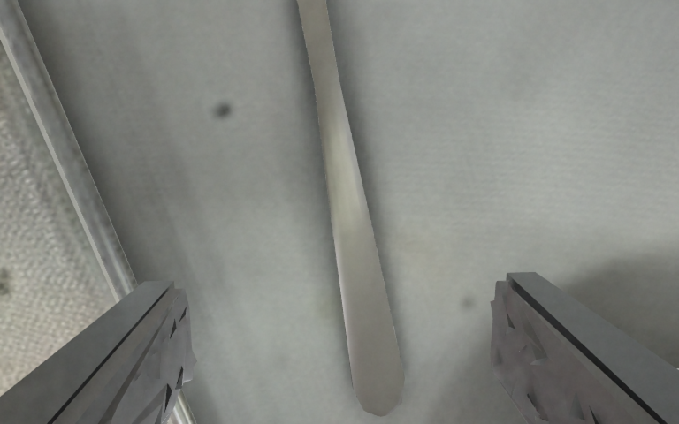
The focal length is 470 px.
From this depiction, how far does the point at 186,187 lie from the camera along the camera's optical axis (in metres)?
0.130

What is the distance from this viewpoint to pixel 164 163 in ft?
0.422

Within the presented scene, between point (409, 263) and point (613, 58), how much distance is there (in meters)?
0.082

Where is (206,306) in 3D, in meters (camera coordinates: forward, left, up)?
(0.136, 0.039, -0.027)

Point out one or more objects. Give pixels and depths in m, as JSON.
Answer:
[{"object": "metal fork", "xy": [370, 347], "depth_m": 0.135}]

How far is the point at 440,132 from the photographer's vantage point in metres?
0.132

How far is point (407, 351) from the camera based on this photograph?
142 millimetres

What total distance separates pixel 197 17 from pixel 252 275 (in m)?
0.072

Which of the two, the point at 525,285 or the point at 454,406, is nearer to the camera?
the point at 525,285

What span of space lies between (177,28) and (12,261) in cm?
7.6

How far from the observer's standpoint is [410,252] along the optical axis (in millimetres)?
137

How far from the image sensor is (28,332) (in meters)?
0.129

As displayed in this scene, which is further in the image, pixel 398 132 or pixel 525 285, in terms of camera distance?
pixel 398 132

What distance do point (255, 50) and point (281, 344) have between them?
84 millimetres

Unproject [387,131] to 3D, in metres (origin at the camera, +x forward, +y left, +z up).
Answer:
(0.131, -0.014, 0.023)

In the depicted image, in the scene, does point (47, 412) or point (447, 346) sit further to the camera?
point (447, 346)

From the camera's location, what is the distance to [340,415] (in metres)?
0.144

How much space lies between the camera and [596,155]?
0.136m
